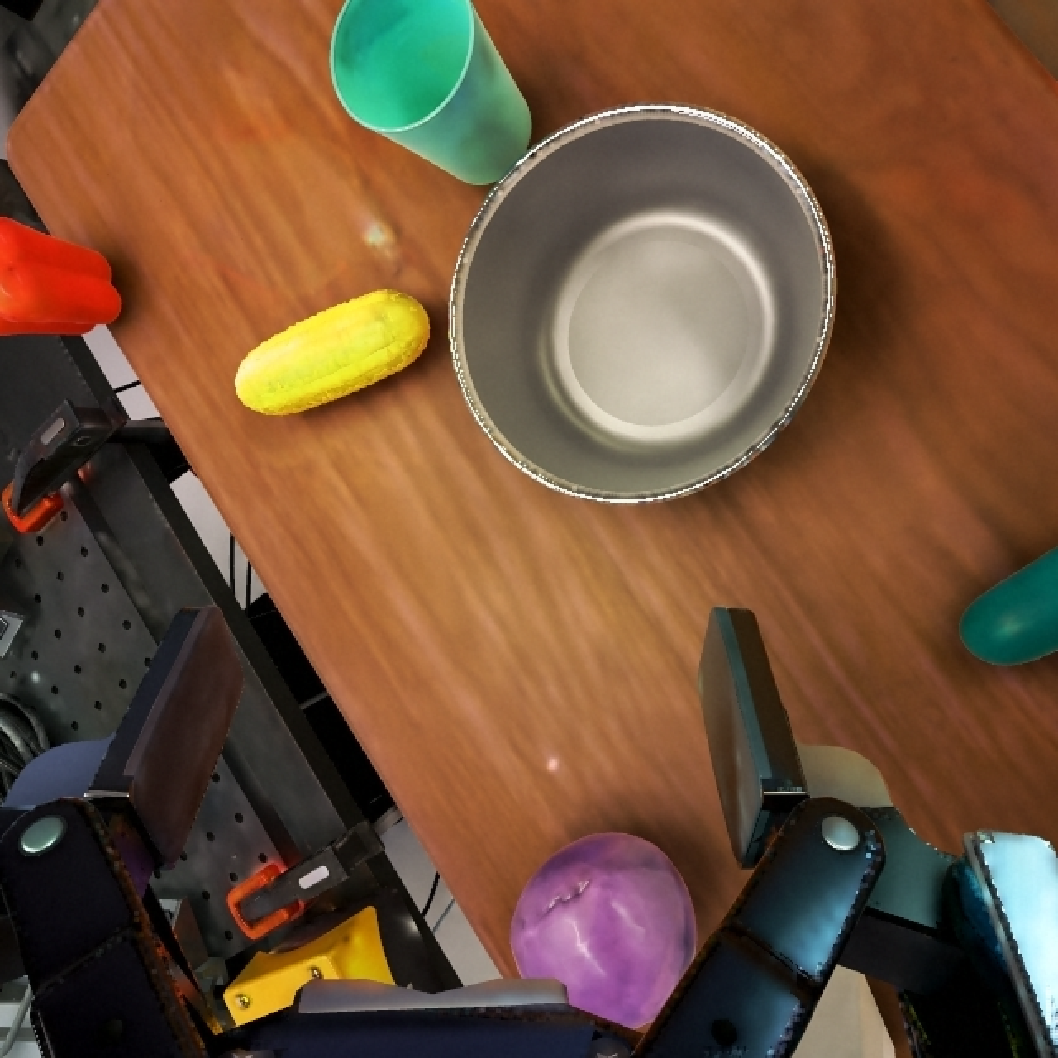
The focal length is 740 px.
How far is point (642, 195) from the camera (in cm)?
26.2
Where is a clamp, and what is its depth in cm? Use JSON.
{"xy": [38, 475], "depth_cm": 40.6}
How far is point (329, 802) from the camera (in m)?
0.400
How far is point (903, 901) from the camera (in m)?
0.092
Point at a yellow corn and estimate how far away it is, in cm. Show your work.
Position in the image: (339, 356)
Edge pixels: (315, 316), (348, 393)
Apparent size = sqrt((348 - 315)**2 + (393 - 316)**2) = 84 px
True size ~ 3.2 cm
Depth = focal length * true size / apparent size = 740 * 3.2 / 84 = 28.2 cm
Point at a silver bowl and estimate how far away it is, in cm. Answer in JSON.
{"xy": [685, 248], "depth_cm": 26.4}
